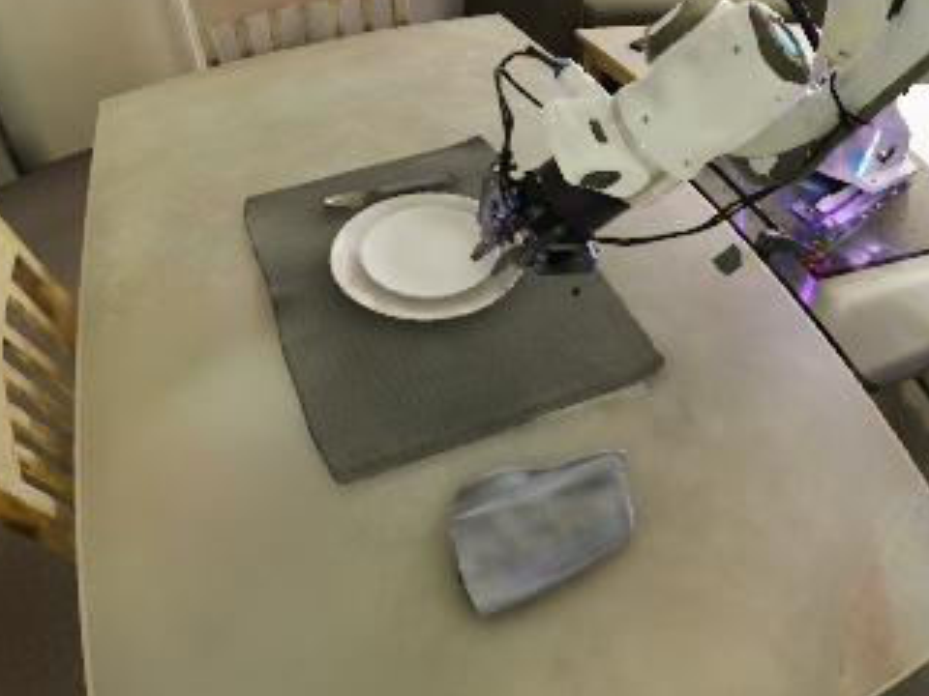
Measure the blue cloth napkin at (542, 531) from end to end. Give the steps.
Real span ≈ 12.8 cm
Opposite edges: (456, 547), (632, 516)
Span in pixels = √((632 − 456)² + (547 − 516)²) = 179 px
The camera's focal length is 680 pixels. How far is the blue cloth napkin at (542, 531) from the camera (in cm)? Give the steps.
Distance from the camera = focal length × real span / span in pixels = 680 × 12.8 / 179 = 48.6 cm
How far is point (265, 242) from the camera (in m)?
0.732
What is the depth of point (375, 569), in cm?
50.4
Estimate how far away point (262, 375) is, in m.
0.625
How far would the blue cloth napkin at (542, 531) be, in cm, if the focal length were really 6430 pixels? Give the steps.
Distance from the camera = focal length × real span / span in pixels = 6430 × 12.8 / 179 = 459.8 cm
